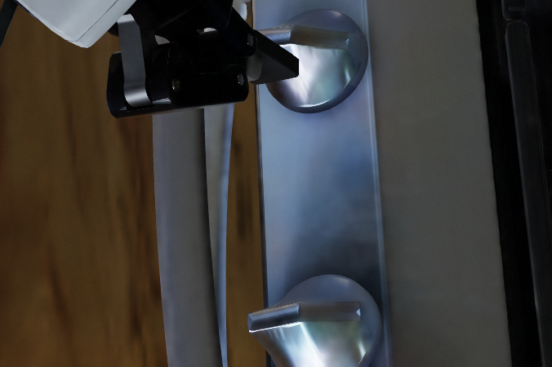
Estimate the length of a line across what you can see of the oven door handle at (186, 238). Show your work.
Actual size ≈ 2.3 cm
Opposite edges: (157, 241), (209, 237)
Apparent size = √((209 − 157)² + (241 − 237)²) = 52 px
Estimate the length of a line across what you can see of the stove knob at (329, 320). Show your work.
Actual size ≈ 5.3 cm
Opposite edges: (247, 320), (381, 320)
Apparent size = 381 − 247 = 134 px
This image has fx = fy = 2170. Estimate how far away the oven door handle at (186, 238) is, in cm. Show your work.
Depth = focal length × actual size ÷ apparent size = 2170 × 2.3 ÷ 52 = 96.0 cm
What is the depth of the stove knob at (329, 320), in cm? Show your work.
Depth = focal length × actual size ÷ apparent size = 2170 × 5.3 ÷ 134 = 85.8 cm
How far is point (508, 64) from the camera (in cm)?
90.4
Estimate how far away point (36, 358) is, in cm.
182.2
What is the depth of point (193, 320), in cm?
94.4
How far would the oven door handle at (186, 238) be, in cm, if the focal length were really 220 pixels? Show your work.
Depth = focal length × actual size ÷ apparent size = 220 × 2.3 ÷ 52 = 9.7 cm
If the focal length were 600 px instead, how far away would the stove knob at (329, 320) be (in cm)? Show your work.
Depth = focal length × actual size ÷ apparent size = 600 × 5.3 ÷ 134 = 23.7 cm
